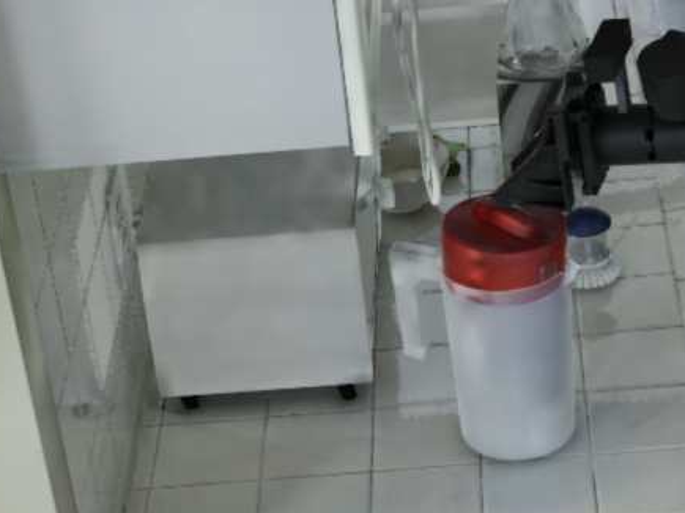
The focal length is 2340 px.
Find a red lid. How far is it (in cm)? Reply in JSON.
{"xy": [481, 250], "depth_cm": 220.9}
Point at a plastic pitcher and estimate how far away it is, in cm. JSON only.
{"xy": [528, 409], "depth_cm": 230.3}
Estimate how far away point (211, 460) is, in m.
2.39
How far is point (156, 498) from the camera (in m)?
2.34
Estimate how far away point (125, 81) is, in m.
1.87
